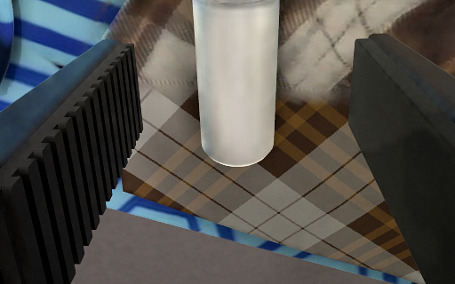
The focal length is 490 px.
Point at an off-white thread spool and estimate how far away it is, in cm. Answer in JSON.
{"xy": [252, 38], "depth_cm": 14.0}
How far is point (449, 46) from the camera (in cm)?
17.2
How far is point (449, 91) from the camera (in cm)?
6.9
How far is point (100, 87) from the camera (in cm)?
8.1
